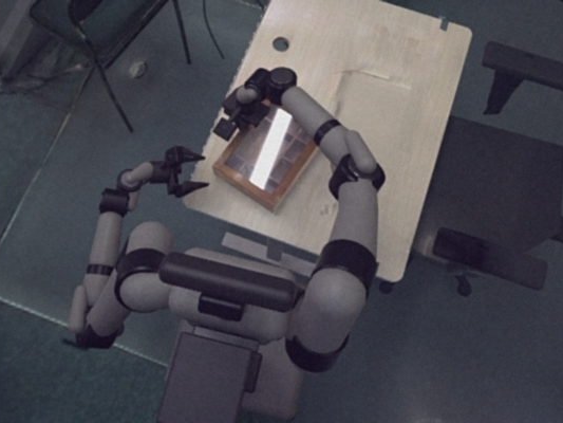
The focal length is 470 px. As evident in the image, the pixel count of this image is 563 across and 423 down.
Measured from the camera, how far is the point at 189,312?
733 mm

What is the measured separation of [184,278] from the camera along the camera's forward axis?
0.60 m

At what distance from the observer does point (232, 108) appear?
1.13m

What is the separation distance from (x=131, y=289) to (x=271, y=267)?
0.747ft

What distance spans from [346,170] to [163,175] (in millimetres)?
506

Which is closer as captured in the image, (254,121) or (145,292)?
(145,292)

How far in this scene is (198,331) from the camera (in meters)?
0.83

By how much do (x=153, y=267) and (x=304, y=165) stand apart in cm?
58.3

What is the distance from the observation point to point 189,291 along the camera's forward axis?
0.73 m

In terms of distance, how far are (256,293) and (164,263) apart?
12.4 centimetres

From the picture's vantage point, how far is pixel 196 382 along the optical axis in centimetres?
65.8

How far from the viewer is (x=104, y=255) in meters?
1.04

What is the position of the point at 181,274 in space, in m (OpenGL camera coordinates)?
(-0.128, -0.080, -0.601)

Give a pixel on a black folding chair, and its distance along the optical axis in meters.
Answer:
[99, 24], 1.645 meters

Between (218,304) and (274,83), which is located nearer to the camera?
(218,304)

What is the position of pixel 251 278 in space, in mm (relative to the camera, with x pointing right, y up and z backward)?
(-38, -86, -610)

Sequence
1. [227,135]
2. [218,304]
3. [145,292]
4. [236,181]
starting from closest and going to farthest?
[218,304] → [145,292] → [227,135] → [236,181]

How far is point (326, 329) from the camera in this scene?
2.251 feet
